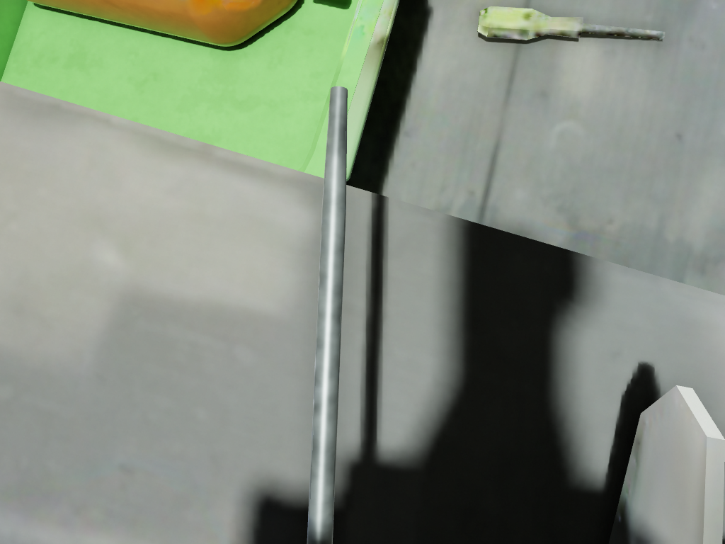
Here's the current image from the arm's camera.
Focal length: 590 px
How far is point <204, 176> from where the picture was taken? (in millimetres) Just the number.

153

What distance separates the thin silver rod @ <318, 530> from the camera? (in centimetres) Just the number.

9.7

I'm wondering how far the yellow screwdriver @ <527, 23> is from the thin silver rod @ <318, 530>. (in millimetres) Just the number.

324

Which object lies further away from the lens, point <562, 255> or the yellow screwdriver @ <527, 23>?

yellow screwdriver @ <527, 23>

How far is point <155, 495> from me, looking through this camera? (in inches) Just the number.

5.8

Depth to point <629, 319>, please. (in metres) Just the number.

0.136

